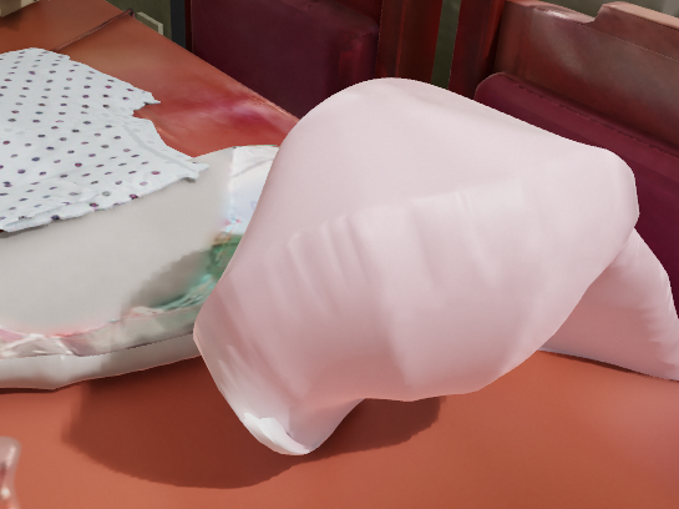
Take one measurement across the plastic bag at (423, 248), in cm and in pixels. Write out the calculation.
Physical span ≈ 16.4 cm
Edges: (391, 77), (452, 394)
Apparent span = sqrt((452 - 391)^2 + (394 - 77)^2) = 323 px
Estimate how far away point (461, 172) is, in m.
0.354
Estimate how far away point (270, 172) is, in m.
0.391
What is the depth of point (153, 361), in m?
0.494
